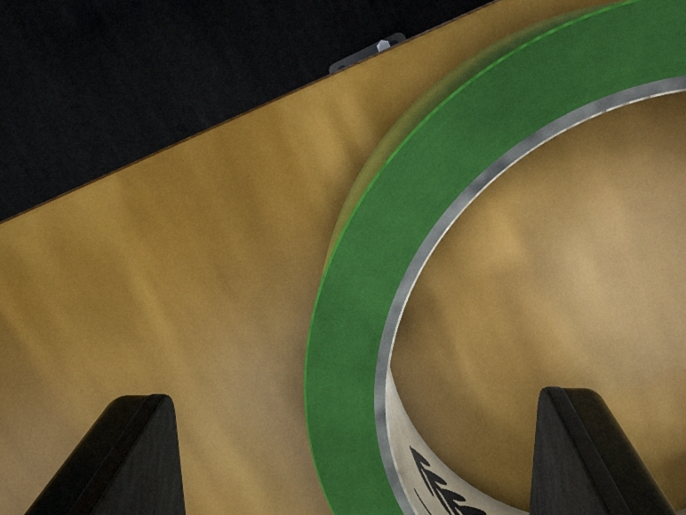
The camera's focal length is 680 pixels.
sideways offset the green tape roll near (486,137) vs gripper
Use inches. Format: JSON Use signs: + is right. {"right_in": 0.6}
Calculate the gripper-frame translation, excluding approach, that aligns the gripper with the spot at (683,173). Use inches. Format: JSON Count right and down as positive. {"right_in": 1.9, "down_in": -1.1}
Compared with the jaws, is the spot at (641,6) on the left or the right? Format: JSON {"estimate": "right"}
